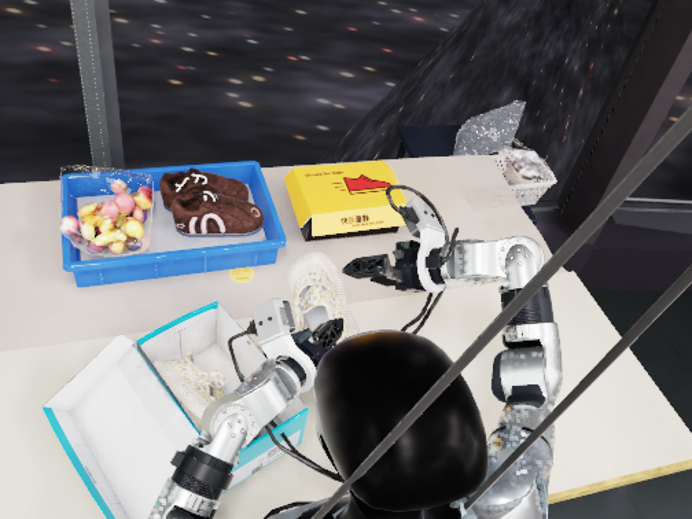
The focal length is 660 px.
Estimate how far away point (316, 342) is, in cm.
86.4
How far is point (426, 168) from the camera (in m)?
1.501
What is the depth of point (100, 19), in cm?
132.5
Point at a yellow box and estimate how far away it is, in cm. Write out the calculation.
Position in the image: (356, 194)
Opposite edges: (340, 163), (348, 237)
Size in pixels = √((348 - 340)² + (237 - 163)²) = 74 px
Physical size ≈ 15.6 cm
Distance from the camera = focal length · physical size / size in pixels = 660 · 15.6 / 74 = 139.1 cm
